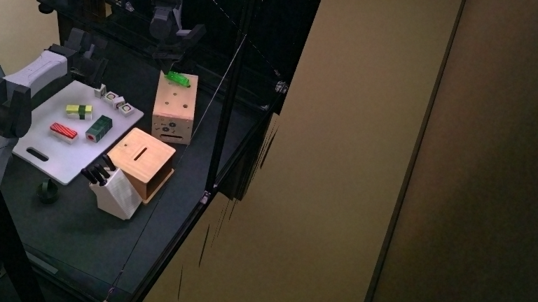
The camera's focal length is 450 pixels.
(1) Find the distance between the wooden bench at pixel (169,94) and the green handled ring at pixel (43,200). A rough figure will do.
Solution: Roughly 0.5 meters
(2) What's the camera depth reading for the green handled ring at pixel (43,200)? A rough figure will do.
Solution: Roughly 1.3 meters
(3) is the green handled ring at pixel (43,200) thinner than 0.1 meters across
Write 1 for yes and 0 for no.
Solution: 1
